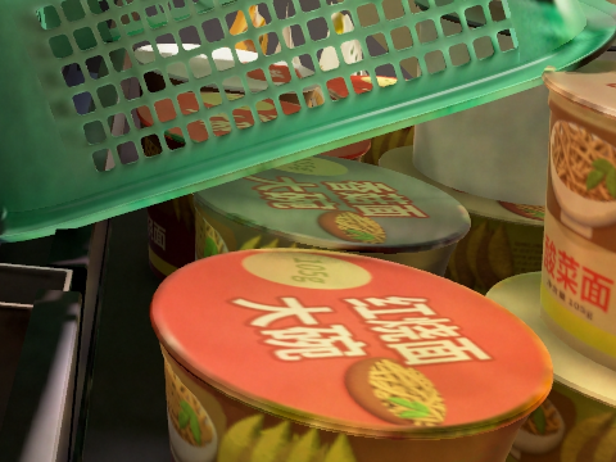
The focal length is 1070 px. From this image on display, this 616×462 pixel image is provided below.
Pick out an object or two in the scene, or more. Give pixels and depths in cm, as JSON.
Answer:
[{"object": "green plastic basket", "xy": [22, 203], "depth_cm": 44.2}]

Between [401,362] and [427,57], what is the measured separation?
0.284 meters

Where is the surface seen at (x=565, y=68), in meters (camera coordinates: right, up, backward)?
(0.104, 0.065, -0.428)

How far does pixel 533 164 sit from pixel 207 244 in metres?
0.202

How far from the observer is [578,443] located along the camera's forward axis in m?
0.400

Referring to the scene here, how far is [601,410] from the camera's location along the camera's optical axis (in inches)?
15.31

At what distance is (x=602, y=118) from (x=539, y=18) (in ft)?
0.262

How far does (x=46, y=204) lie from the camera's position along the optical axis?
17.24 inches

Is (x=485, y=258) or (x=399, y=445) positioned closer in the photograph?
(x=399, y=445)

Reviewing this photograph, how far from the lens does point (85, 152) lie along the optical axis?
433 millimetres

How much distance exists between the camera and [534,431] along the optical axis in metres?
0.414

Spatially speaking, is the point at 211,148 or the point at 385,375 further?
the point at 211,148

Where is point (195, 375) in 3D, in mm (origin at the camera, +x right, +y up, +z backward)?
(-35, -45, -335)

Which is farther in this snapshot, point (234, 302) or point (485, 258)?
point (485, 258)

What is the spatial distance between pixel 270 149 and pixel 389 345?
0.103 metres

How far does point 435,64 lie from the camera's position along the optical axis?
599 millimetres

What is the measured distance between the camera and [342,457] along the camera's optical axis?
32.7 centimetres

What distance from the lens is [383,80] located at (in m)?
0.856
